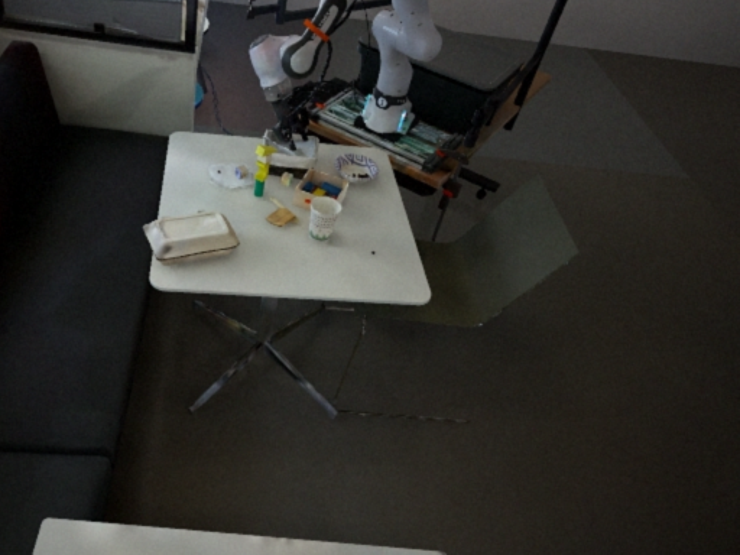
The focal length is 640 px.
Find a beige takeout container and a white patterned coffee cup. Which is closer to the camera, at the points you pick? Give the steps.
Beige takeout container: at (181, 244), depth: about 166.0 cm
White patterned coffee cup: at (325, 211), depth: about 185.1 cm
Depths: 166.0 < 185.1
Answer: beige takeout container
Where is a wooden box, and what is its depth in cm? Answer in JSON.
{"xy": [314, 178], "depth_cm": 202.7}
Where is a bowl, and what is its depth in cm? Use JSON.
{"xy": [360, 161], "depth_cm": 215.6}
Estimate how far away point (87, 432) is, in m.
1.60
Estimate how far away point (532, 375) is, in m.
2.56
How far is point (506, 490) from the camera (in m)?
2.17
